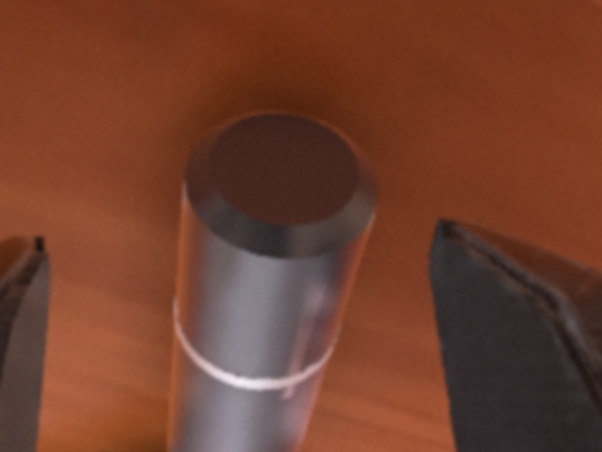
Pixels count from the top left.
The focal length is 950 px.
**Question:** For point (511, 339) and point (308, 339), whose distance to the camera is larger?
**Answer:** point (308, 339)

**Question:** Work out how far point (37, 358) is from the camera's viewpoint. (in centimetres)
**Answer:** 9.0 centimeters

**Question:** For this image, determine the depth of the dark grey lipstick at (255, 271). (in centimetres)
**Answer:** 10.0 centimeters

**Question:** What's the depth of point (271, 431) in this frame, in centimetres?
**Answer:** 13.0 centimeters

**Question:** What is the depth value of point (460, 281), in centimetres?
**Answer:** 9.5 centimeters

